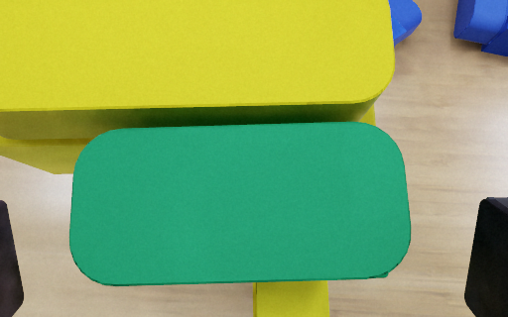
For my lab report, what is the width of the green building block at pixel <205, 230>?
~1.1 inches.
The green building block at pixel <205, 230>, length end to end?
~2.3 inches.
